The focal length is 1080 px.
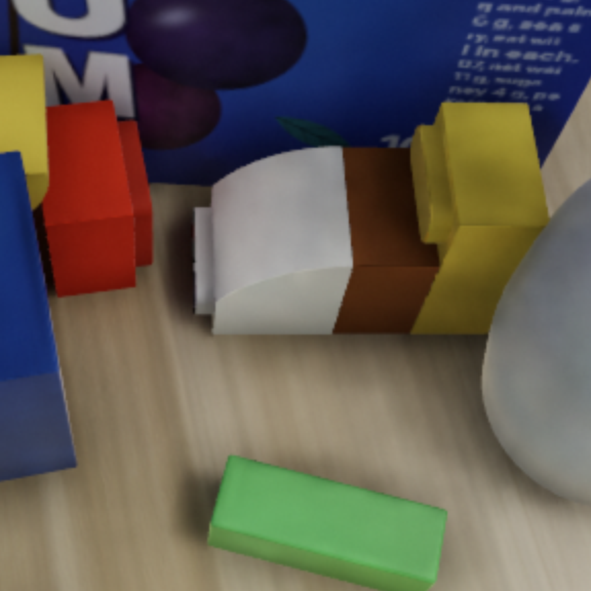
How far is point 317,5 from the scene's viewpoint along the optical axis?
22.8 cm

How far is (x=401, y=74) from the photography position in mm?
243

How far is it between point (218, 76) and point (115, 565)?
111mm

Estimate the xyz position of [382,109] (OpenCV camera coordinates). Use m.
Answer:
(0.020, -0.043, 0.253)

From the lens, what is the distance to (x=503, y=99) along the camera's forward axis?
0.249 m

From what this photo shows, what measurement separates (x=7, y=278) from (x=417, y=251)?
0.292ft

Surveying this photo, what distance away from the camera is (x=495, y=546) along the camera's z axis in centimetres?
24.0

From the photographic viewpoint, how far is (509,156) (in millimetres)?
233

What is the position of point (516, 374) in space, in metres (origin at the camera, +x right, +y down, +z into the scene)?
(0.046, 0.017, 0.227)

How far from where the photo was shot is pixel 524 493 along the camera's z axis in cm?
24.7

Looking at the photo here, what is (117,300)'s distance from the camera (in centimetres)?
26.0

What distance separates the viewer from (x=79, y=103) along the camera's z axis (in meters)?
0.247

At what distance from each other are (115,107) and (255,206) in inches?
1.62
